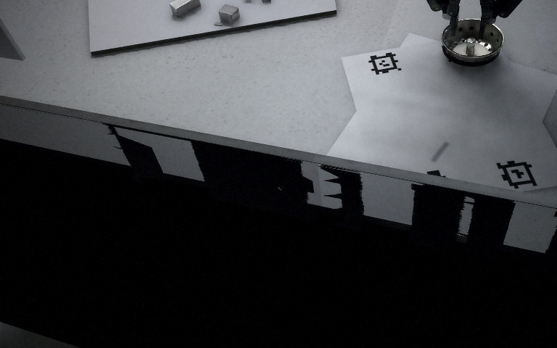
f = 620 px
Query: How far into the scene is point x=15, y=148, counting from the camera?
Result: about 87.2 cm
Query: I'm trying to figure out how much farther back point x=73, y=174 is than point x=442, y=257. Any idea?
Result: about 15.3 cm
Query: what depth is the grey block at x=230, y=16 at
Result: about 93.8 cm
Query: How far are point x=304, y=108 and the grey block at x=230, y=16 from each other?
Result: about 21.4 cm
